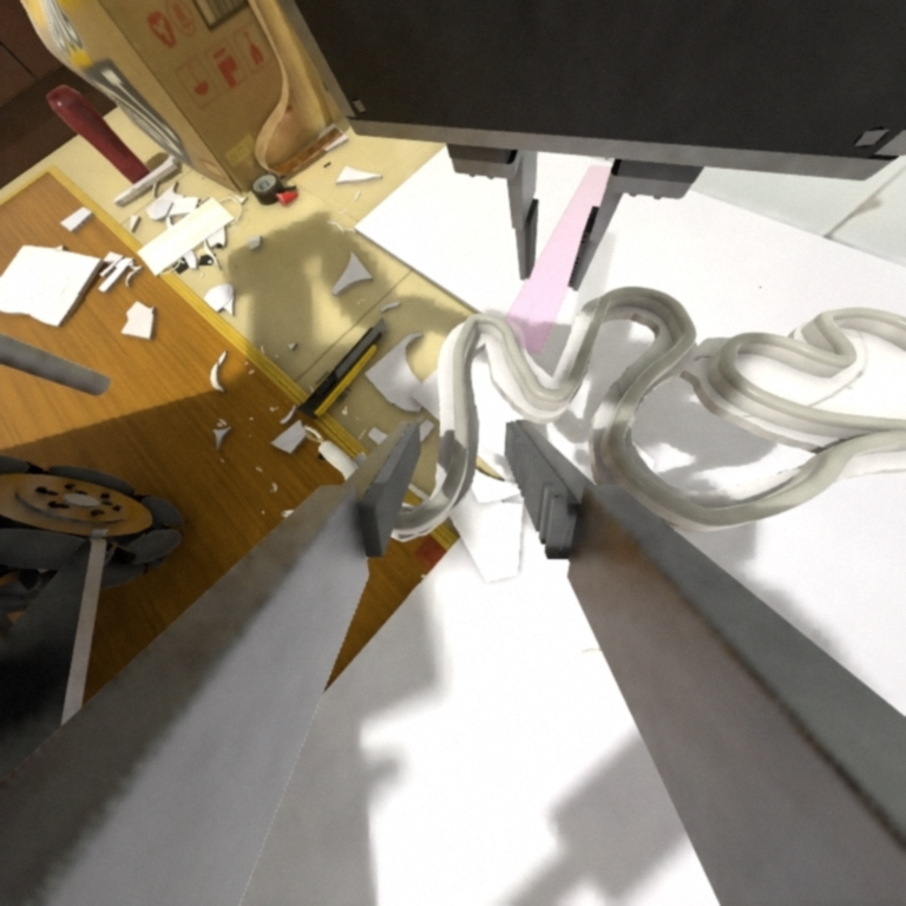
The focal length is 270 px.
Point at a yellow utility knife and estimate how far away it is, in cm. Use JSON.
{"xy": [353, 362], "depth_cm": 36.7}
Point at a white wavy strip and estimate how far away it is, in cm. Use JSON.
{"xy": [778, 382], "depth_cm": 13.4}
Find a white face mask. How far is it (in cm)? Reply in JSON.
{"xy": [155, 257], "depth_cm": 49.5}
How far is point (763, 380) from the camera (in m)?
0.135
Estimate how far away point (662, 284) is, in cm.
35.0
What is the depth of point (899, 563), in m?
0.242
